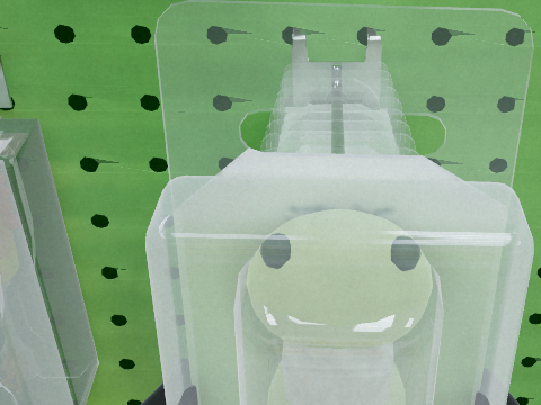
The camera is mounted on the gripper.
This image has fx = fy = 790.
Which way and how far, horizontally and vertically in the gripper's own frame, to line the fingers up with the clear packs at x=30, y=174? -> Left 10.8 cm, down 5.2 cm.
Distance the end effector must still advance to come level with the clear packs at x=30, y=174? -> About 15.1 cm.
